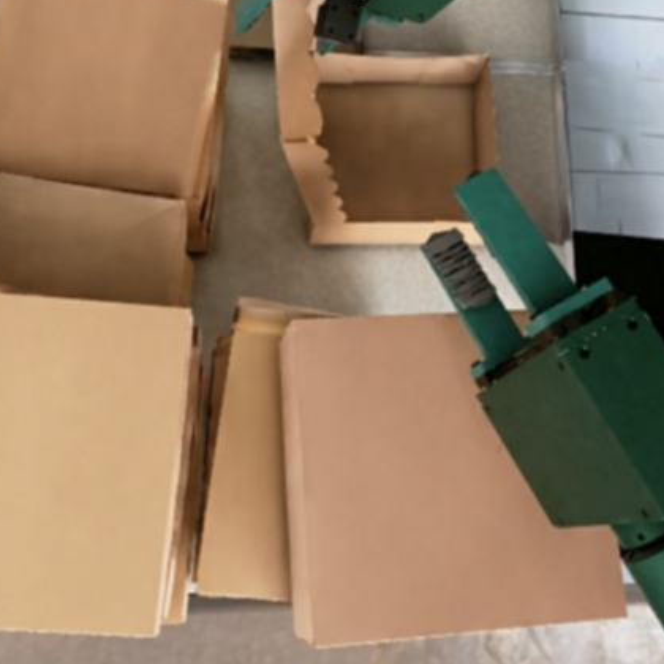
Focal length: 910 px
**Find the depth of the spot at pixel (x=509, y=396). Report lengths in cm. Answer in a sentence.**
The camera sees the spot at pixel (x=509, y=396) at a depth of 48.8 centimetres.

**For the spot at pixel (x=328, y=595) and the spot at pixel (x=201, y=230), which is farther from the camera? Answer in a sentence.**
As for the spot at pixel (x=328, y=595) and the spot at pixel (x=201, y=230), the farther away is the spot at pixel (x=201, y=230).

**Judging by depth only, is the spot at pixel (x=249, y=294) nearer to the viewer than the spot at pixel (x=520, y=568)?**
no

